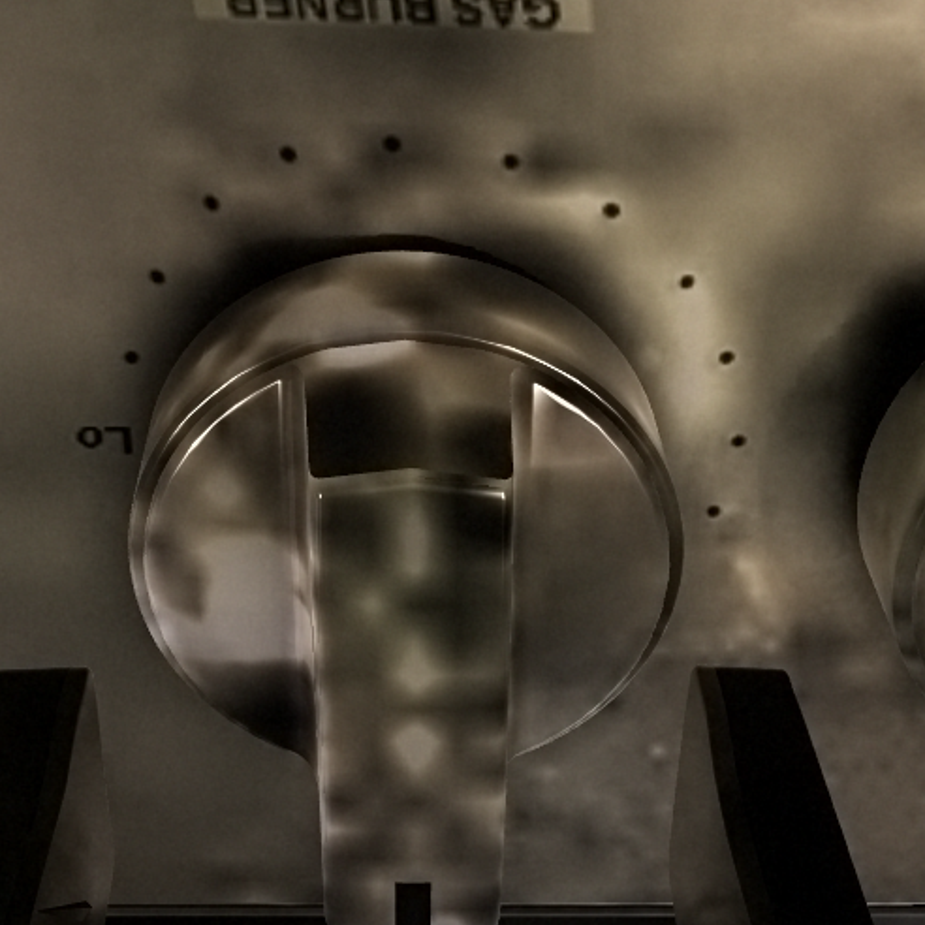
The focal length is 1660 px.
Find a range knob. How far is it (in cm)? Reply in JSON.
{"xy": [425, 446], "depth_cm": 12.4}
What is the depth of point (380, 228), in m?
0.15
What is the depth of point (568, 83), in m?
0.15
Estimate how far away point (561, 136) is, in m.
0.15
